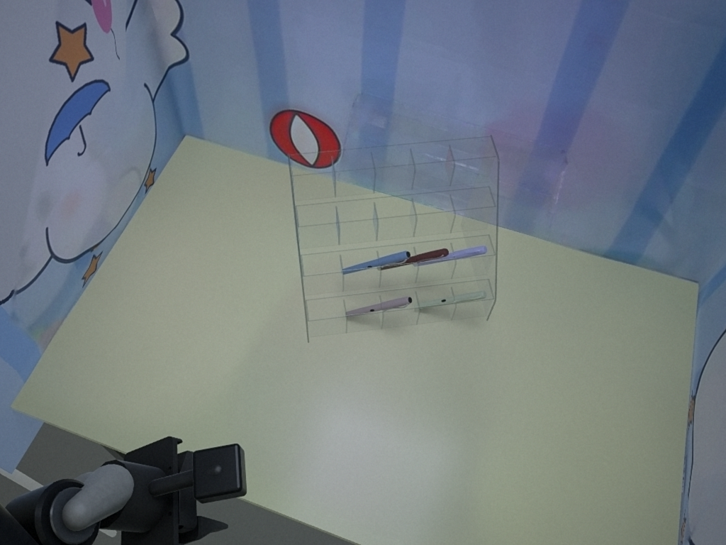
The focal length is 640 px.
The surface at (x=138, y=537) to the clear acrylic display stand near (x=369, y=213), how far?
=> 60.7cm
Please compute the straight-line distance between the surface at (x=405, y=304) and the surface at (x=119, y=518).
=> 57.2cm
Which is the more distant of the surface at (x=208, y=479) and the clear acrylic display stand near (x=369, y=213)?
=> the clear acrylic display stand near (x=369, y=213)
What's the depth of the surface at (x=119, y=518) in this frame?
=> 53.8cm
Which is nearer to us in this shot, the surface at (x=405, y=304) or the surface at (x=138, y=537)?
=> the surface at (x=138, y=537)
